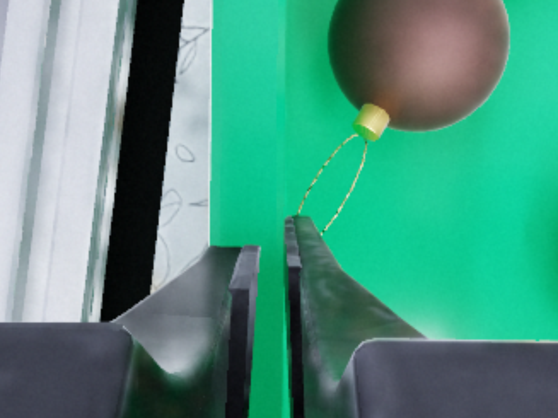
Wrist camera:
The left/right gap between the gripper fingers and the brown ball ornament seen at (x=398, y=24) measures 25 mm right.
